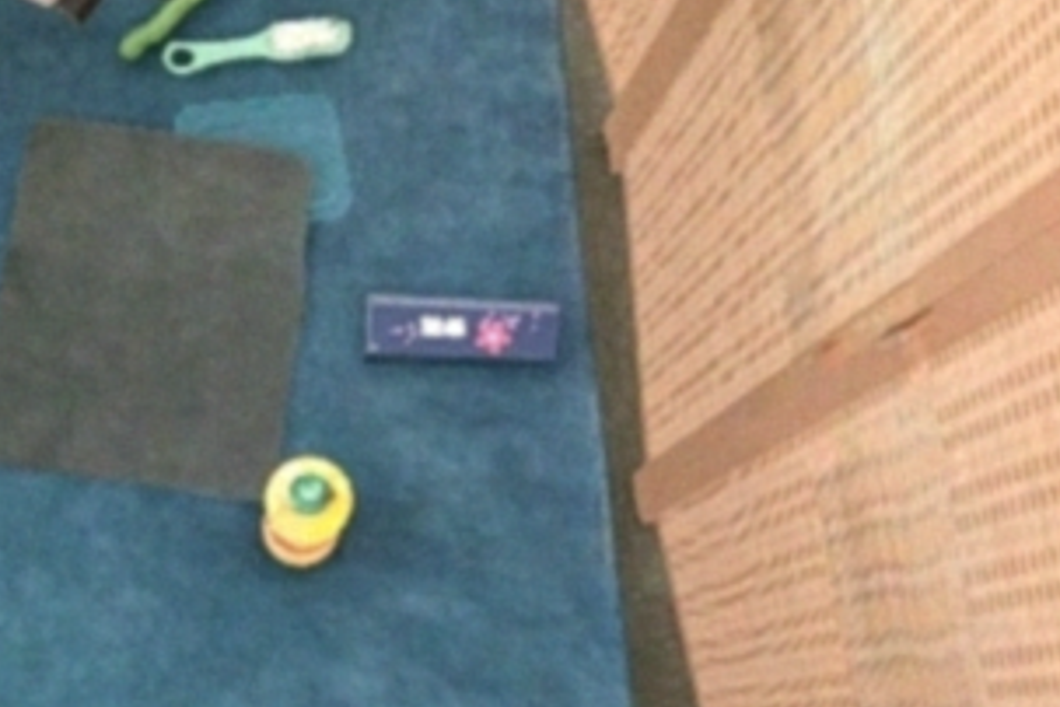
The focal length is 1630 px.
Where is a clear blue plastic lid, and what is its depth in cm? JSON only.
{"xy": [239, 124], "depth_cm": 138.8}
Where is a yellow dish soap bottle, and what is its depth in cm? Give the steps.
Location: (299, 533)
Opposite edges: (265, 511), (348, 511)
Size in pixels = 348 − 265 = 83 px
True size ≈ 5.8 cm
Depth = focal length × true size ÷ size in pixels = 1630 × 5.8 ÷ 83 = 113.9 cm
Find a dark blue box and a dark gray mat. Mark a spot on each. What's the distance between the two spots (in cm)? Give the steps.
Dark blue box: pixel (432, 327), depth ≈ 134.9 cm
Dark gray mat: pixel (110, 306), depth ≈ 133.9 cm
Difference across the image ≈ 26.4 cm
Depth difference = 134.9 − 133.9 = 1.0 cm
Total distance = √(difference across the image² + depth difference²) = √(26.4² + 1.0²) = 26.4 cm
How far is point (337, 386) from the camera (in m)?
1.36
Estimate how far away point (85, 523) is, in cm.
130.3
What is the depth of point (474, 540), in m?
1.35
